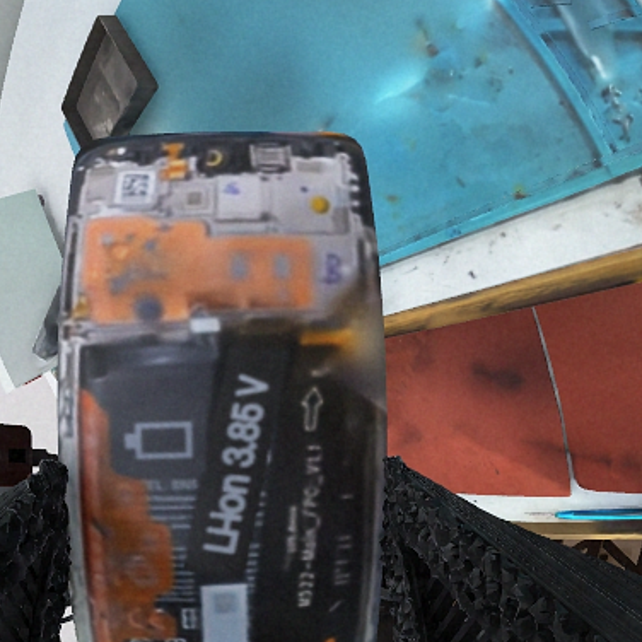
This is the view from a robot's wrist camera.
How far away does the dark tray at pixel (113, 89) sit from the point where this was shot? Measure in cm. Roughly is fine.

Somewhere near 30 centimetres.

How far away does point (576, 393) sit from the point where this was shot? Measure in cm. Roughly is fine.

Somewhere near 23 centimetres.

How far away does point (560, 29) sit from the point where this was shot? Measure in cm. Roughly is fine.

Somewhere near 13 centimetres.

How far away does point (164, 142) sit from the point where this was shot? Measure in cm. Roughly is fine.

Somewhere near 10 centimetres.

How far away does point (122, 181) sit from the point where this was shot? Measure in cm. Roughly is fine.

Somewhere near 10 centimetres.

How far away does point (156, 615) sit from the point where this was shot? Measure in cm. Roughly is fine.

Somewhere near 8 centimetres.

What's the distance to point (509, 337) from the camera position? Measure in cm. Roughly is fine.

I'd say 25 centimetres.

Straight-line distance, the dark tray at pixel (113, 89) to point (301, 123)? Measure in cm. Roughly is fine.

Straight line: 20 centimetres.

